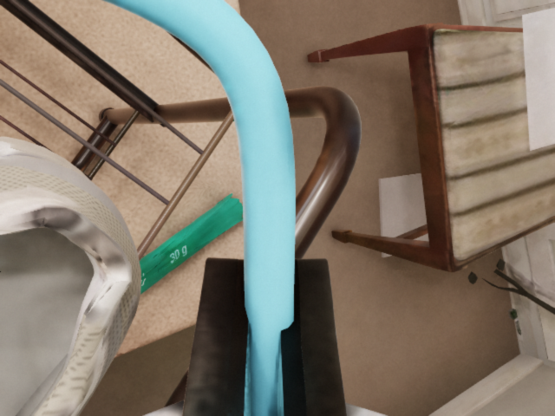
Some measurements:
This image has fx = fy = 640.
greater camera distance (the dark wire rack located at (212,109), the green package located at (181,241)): the green package
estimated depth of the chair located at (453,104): 1.250m
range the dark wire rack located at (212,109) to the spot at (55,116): 0.261m
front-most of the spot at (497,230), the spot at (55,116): the spot at (55,116)
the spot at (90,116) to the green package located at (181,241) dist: 0.146m
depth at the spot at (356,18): 1.668m
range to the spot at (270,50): 1.550m
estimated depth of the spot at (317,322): 0.083m
